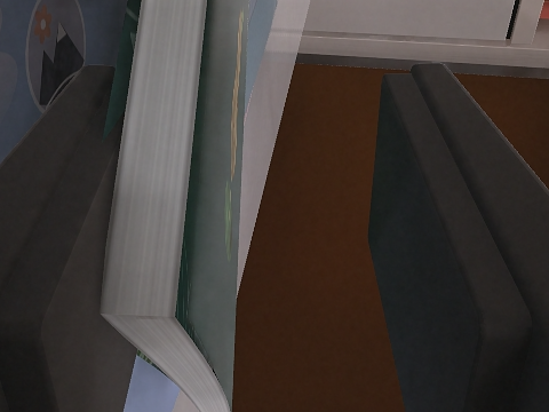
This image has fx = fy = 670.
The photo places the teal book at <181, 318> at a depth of 9.7 centimeters.
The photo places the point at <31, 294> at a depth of 4.1 centimeters.
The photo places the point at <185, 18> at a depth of 6.3 centimeters.
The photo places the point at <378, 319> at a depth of 47.1 centimeters.
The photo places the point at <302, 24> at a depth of 57.1 centimeters.
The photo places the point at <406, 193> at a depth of 6.1 centimeters.
